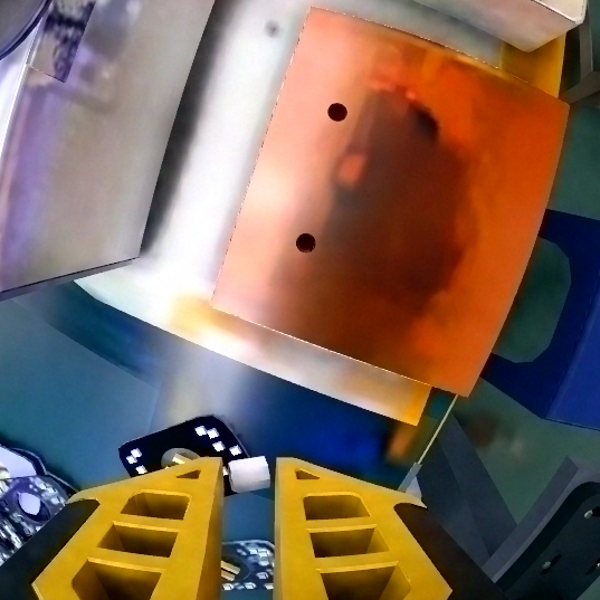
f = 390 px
Need depth of the point at 200,367 from the camera. Give it in meters.
0.150 m
What's the distance from my viewpoint to the flat rectangular block located at 418,269? Give it in meters.
0.128 m
How far does the camera sit from the blue stool located at 588,359? Give it in meters.
0.439 m
Check whether the point at 149,493 lies at a greater depth than the beige stool located at 594,83. Reply YES or NO.
NO
